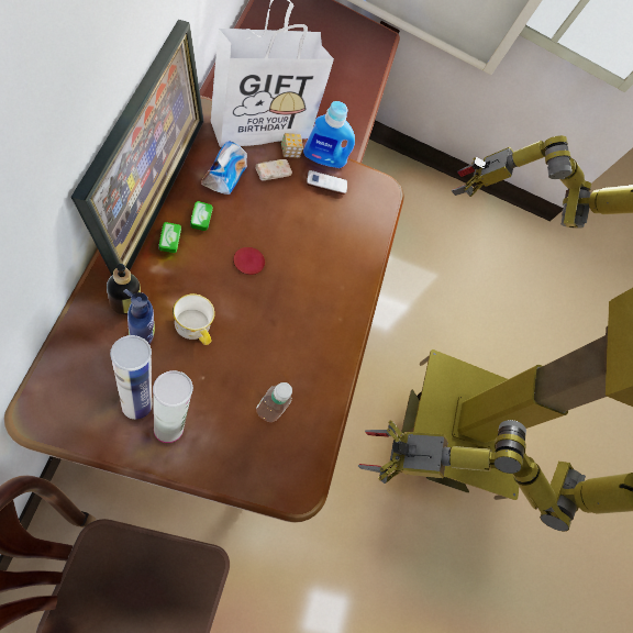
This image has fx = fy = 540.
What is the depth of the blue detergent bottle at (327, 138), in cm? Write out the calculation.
Actual size ≈ 14.5 cm
Edge pixels: (311, 132), (352, 149)
Size in the image = √((352 - 311)² + (149 - 132)²) = 44 px
Distance from the camera = focal length × actual size / size in the image = 540 × 14.5 / 44 = 178.0 cm
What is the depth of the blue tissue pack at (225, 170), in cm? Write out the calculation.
Actual size ≈ 15.3 cm
Edge pixels: (214, 190), (240, 147)
Size in the image = √((240 - 214)² + (190 - 147)²) = 50 px
Distance from the camera = focal length × actual size / size in the image = 540 × 15.3 / 50 = 165.2 cm
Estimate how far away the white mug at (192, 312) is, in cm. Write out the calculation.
Actual size ≈ 12.1 cm
Edge pixels: (189, 339), (195, 294)
Size in the image = √((195 - 189)² + (339 - 294)²) = 45 px
Distance from the camera = focal length × actual size / size in the image = 540 × 12.1 / 45 = 145.2 cm
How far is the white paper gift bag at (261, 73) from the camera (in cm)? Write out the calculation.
Actual size ≈ 32.7 cm
Edge pixels: (214, 70), (327, 79)
Size in the image = √((327 - 214)² + (79 - 70)²) = 113 px
Distance from the camera = focal length × actual size / size in the image = 540 × 32.7 / 113 = 156.3 cm
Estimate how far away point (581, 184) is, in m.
1.702
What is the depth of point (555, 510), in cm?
131.1
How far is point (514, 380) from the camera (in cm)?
189.7
